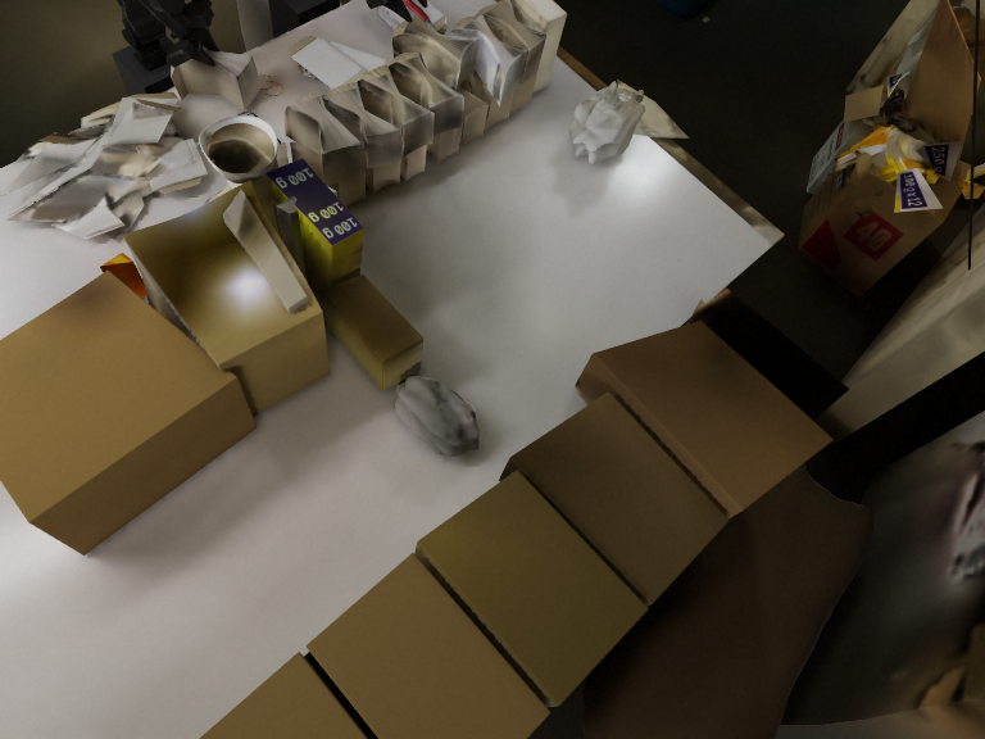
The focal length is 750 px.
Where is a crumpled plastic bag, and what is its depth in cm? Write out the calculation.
Location: (617, 121)
Edge pixels: (588, 156), (620, 88)
Size in the image = sqrt((620 - 588)**2 + (156 - 88)**2) = 75 px
Physical size ~ 17.8 cm
Depth = focal length * physical size / size in the image = 750 * 17.8 / 75 = 178.0 cm
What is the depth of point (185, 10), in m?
1.662
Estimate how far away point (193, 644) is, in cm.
133.6
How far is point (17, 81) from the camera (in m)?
2.940
